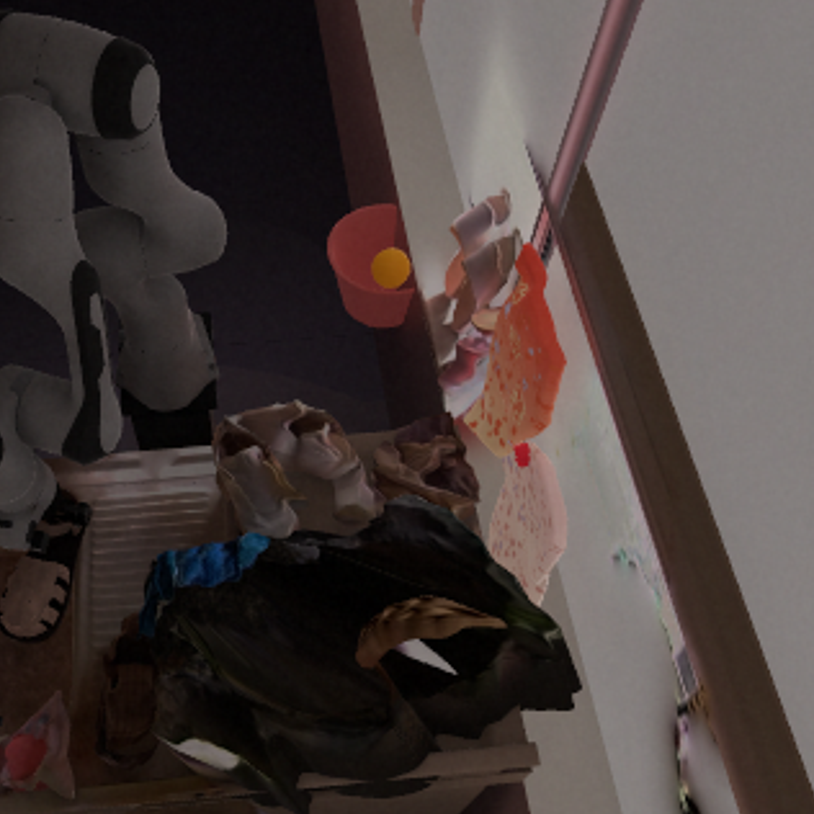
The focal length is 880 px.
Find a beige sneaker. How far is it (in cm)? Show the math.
Position in the image: (320, 439)
Endpoints: (271, 407), (375, 510)
Size in pixels = √((375 - 271)² + (510 - 407)²) = 146 px
Real size ≈ 24.2 cm
Depth = focal length × real size / size in pixels = 880 × 24.2 / 146 = 145.9 cm
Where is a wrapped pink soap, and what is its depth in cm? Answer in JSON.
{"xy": [27, 758], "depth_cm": 124.9}
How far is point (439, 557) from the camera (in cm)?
125.0
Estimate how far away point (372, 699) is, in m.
1.20
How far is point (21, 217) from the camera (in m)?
0.94
